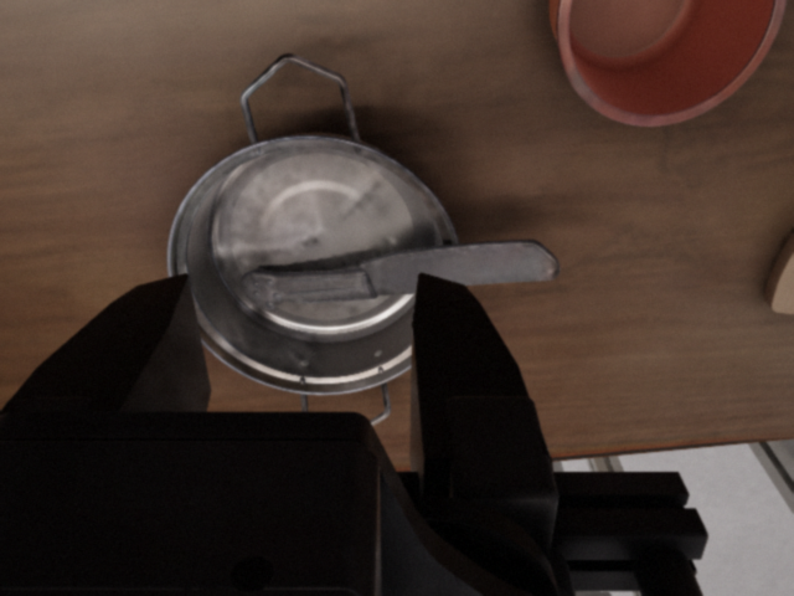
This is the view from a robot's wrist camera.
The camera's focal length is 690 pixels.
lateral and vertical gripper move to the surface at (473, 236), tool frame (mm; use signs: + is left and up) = -44, -46
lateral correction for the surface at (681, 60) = right
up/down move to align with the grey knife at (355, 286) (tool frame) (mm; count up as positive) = -54
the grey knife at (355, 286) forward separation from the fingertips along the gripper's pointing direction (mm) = 114
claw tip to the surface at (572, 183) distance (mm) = 162
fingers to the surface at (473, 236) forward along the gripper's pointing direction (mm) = 138
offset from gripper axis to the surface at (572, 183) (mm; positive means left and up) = -79, -25
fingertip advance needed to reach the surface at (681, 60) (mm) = 123
